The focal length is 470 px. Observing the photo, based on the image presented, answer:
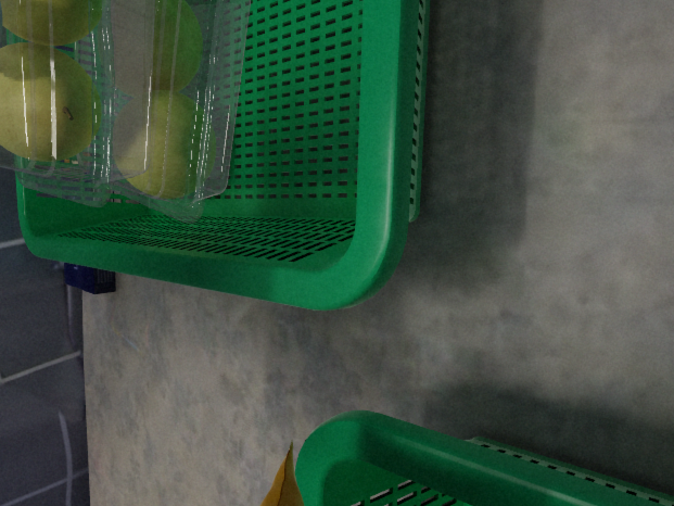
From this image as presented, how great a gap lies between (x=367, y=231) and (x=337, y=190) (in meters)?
0.125

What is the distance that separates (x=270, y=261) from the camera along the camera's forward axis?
0.649ft

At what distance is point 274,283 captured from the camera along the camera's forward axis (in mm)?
188

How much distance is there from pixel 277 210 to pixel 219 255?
0.327 feet

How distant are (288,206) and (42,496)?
529 millimetres

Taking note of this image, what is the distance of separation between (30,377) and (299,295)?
517mm

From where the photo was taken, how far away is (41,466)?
53.7 centimetres

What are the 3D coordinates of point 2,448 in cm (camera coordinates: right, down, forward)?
(-39.2, 23.0, 51.0)

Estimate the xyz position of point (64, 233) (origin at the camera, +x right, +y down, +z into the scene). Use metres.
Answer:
(-0.207, -0.014, 0.340)

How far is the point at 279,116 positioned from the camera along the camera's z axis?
305mm

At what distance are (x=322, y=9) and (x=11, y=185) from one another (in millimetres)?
406

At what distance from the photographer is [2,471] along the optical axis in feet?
1.655

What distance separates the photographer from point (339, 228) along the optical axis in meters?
0.249

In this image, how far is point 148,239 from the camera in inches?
11.06

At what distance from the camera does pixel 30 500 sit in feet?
1.747

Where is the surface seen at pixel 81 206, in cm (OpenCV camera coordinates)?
(-21.1, -3.7, 37.1)

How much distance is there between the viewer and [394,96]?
0.151 meters
